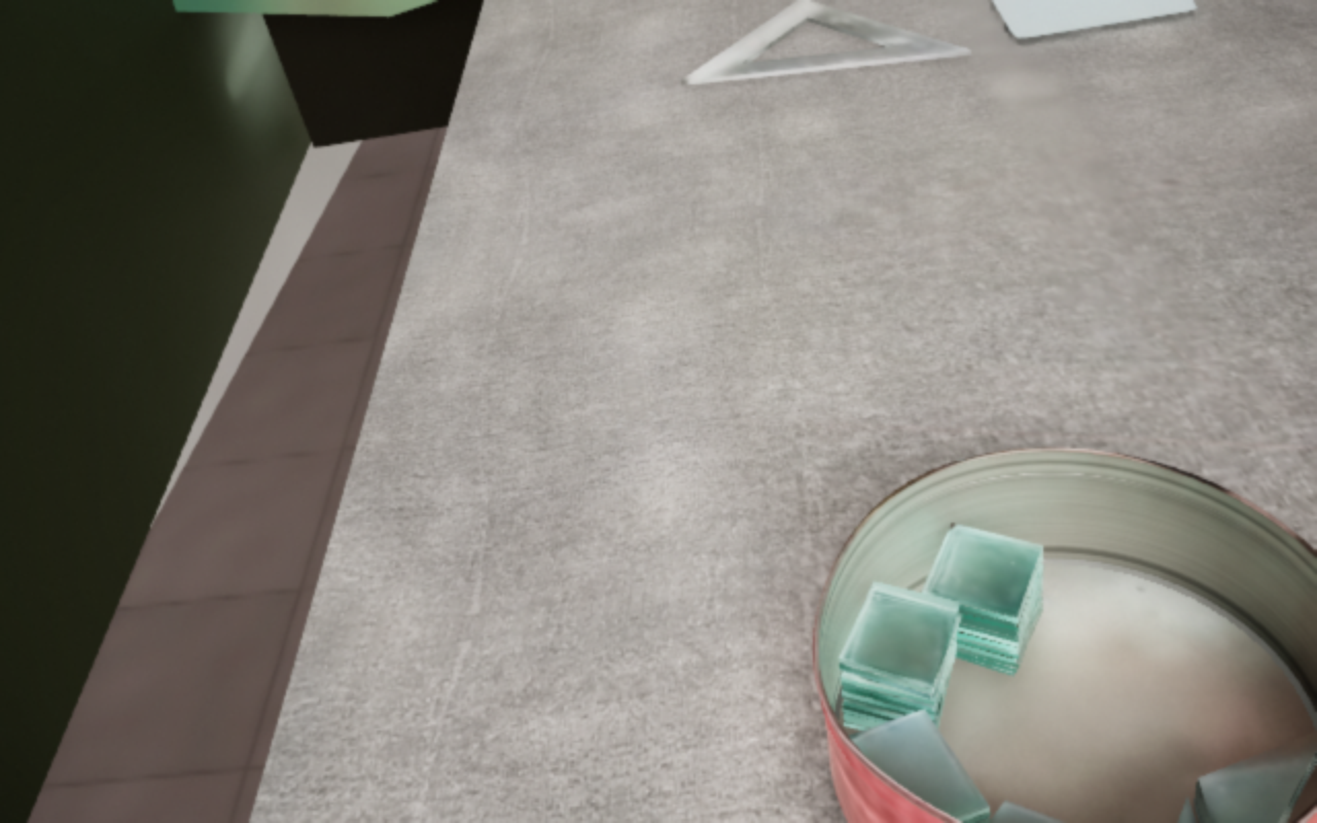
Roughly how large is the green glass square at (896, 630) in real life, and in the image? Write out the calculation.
True span ≈ 4.4 cm
Edge pixels: (856, 619), (946, 645)
Span in pixels = √((946 − 856)² + (645 − 619)²) = 94 px
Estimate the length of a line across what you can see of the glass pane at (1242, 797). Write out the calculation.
True span ≈ 4.7 cm
Edge pixels: (1206, 812), (1306, 773)
Span in pixels = √((1306 − 1206)² + (812 − 773)²) = 107 px
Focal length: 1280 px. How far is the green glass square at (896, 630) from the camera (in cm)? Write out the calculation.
Distance = focal length × true span / span in pixels = 1280 × 4.4 / 94 = 59.9 cm
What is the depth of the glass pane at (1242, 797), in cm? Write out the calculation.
Distance = focal length × true span / span in pixels = 1280 × 4.7 / 107 = 56.2 cm
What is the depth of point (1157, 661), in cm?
61.4
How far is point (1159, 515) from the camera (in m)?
0.622
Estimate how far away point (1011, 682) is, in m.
0.619
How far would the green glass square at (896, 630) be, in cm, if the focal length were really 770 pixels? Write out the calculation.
Distance = focal length × true span / span in pixels = 770 × 4.4 / 94 = 36.0 cm
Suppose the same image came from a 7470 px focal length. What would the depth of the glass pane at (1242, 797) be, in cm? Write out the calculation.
Distance = focal length × true span / span in pixels = 7470 × 4.7 / 107 = 328.1 cm
